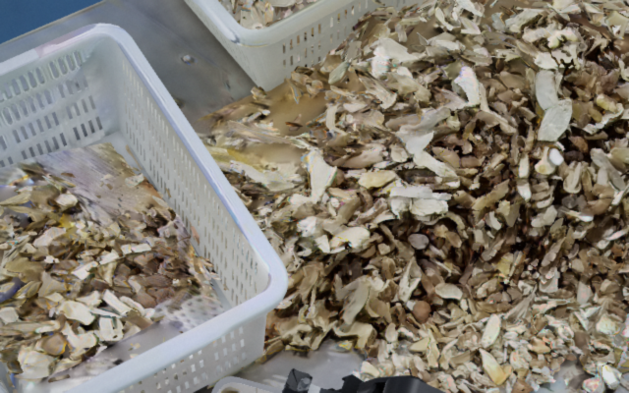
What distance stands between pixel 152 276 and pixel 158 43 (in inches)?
17.53

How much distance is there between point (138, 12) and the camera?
229.0 centimetres

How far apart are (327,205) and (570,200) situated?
310 millimetres

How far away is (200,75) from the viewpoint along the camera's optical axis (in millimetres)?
2203

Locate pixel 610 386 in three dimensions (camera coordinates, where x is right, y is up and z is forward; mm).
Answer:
(367, -236, 1823)

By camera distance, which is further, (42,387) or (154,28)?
(154,28)

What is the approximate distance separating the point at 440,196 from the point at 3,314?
58.5 cm

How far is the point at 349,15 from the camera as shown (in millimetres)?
2094

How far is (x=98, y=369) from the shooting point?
186.9 cm

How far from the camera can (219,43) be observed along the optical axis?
88.07 inches

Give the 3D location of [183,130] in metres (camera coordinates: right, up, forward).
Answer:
(-0.170, 0.086, 1.903)

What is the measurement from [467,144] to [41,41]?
756 millimetres

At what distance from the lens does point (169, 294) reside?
1.957 m

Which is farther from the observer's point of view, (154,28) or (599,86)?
(154,28)

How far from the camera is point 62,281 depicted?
1.934 metres

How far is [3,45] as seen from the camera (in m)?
2.272
